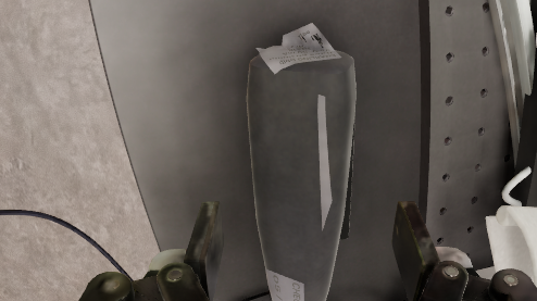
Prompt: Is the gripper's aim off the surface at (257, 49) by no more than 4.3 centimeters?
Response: no

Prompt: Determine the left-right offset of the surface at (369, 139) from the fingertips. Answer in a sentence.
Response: Seen from the wrist camera, the surface at (369, 139) is offset from the fingertips by 3.7 centimeters to the right.

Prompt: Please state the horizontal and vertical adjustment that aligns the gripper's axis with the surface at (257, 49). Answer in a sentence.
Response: The in-plane displacement from the gripper axis to the surface at (257, 49) amounts to 2.2 centimeters to the left and 5.4 centimeters up.

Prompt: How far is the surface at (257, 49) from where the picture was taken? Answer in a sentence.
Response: The surface at (257, 49) appears at a camera distance of 19.2 centimeters.

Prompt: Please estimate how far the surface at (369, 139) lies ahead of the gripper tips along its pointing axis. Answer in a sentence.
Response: The fingertips would come level with the surface at (369, 139) after a forward move of 7.3 centimeters.

